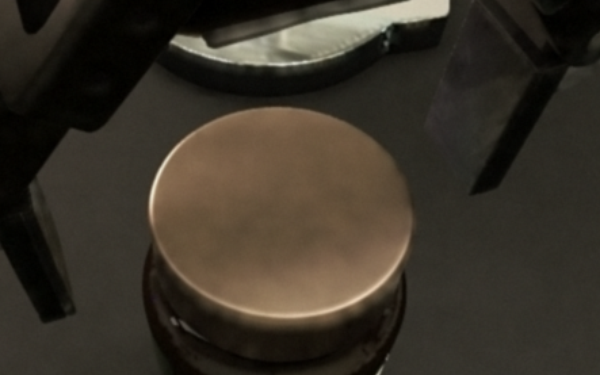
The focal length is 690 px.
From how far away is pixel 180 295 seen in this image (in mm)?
133

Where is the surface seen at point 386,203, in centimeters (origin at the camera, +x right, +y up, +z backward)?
(1.7, -0.4, -14.3)

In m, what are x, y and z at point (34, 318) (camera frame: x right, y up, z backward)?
(-0.099, -0.049, -0.244)

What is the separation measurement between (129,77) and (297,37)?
9.74 inches

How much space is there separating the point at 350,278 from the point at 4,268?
0.576ft

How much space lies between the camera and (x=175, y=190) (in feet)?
0.46

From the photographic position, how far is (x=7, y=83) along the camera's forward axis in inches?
3.02

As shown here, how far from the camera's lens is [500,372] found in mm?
248

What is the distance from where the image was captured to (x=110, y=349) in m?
0.24

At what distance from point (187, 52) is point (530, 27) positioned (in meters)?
0.20

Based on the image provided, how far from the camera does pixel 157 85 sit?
0.32m

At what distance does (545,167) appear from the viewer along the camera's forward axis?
1.013ft

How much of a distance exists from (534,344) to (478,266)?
0.116 ft

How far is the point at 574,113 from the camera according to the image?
0.33m

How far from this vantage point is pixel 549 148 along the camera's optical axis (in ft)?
1.03

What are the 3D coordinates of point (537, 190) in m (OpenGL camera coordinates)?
(0.096, -0.002, -0.301)
